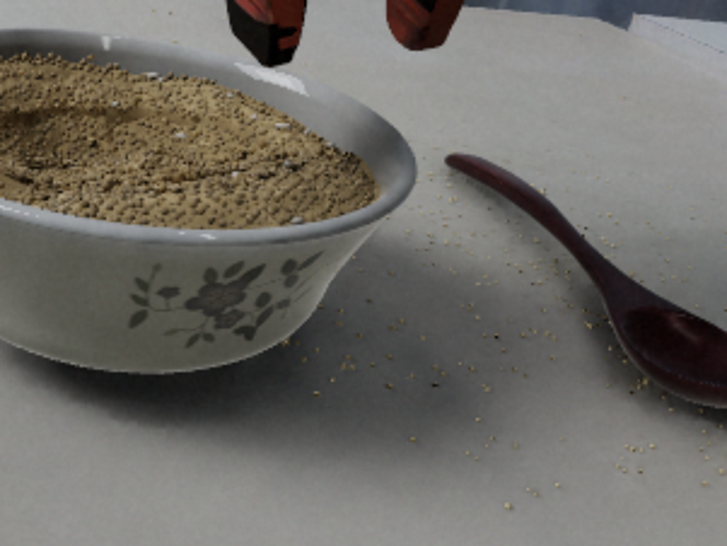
camera range to the point at column 121, row 165: 9.2 in.
the white bowl seen at column 66, row 286 camera distance: 6.9 in.
the brown wooden spoon seen at column 670, row 353 depth from viewpoint: 11.1 in.
the brown wooden spoon seen at column 670, row 353 distance from the white bowl seen at column 66, row 286: 7.1 in.
viewer distance to the point at column 136, row 15: 19.5 in.
the point at column 136, row 518 vs the point at column 76, row 143 closest: The point at column 136, row 518.
